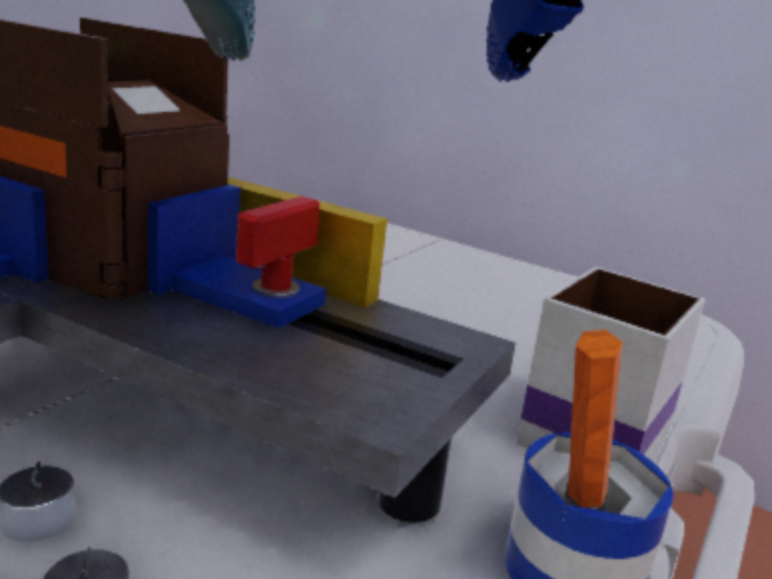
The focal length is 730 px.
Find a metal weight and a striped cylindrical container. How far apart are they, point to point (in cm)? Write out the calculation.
Metal weight: pixel (38, 512), depth ≈ 25.2 cm
Striped cylindrical container: pixel (605, 550), depth ≈ 23.9 cm
Offset in the image plane ≈ 19.2 cm
Depth offset = 25.2 - 23.9 = 1.3 cm
Straight-line distance = sqrt(offset in the image plane^2 + depth offset^2) = sqrt(19.2^2 + 1.3^2) = 19.2 cm
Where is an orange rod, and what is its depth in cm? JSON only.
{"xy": [591, 456], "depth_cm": 23.5}
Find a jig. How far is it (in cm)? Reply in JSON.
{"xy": [232, 298], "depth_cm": 30.7}
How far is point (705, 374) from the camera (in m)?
0.455
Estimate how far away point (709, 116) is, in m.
0.654
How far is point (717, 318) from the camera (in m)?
0.692
